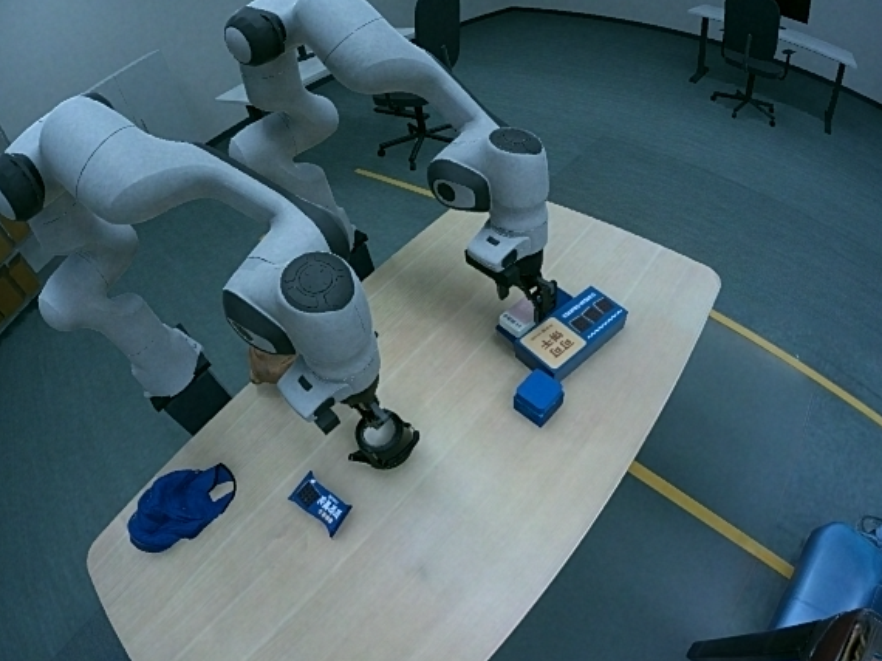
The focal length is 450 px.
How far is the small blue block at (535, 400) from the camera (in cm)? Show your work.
True size: about 7.8 cm
Opposite edges: (525, 416), (552, 378)
Size in pixels = sqrt((552 - 525)^2 + (416 - 378)^2) = 47 px
Depth = focal length * true size / size in pixels = 450 * 7.8 / 47 = 74.7 cm
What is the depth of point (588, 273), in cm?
94.1
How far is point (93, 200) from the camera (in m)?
0.374
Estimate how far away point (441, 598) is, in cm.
59.3
